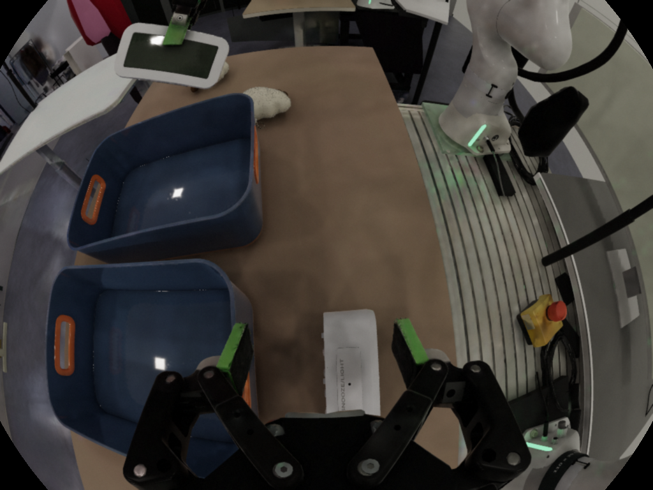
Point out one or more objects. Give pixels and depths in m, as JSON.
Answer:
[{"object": "white digital clock", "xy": [139, 46], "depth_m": 0.168}, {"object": "blue basket", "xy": [187, 152], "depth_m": 0.360}]

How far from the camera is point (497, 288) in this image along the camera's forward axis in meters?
0.438

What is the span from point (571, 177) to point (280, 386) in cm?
89.0

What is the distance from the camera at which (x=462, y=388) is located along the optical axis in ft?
0.291

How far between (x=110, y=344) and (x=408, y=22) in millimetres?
1820

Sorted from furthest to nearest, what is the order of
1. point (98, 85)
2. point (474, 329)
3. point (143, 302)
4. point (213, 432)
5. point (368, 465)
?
point (98, 85) > point (474, 329) > point (143, 302) > point (213, 432) > point (368, 465)

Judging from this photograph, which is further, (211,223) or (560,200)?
(560,200)

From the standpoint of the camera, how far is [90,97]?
21.16 inches

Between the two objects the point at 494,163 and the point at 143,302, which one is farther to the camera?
the point at 494,163

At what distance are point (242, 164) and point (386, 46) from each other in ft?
4.904

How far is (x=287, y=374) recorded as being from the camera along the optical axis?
0.256 m

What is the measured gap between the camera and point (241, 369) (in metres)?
0.116

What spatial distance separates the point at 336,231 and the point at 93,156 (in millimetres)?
398

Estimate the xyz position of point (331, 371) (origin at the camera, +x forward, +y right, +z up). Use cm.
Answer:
(19.7, 0.4, -10.6)

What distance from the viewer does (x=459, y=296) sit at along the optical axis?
43.3cm

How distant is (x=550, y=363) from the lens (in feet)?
1.155

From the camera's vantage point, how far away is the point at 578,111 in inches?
10.06

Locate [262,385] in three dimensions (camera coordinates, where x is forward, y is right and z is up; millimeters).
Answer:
(250, -72, -156)
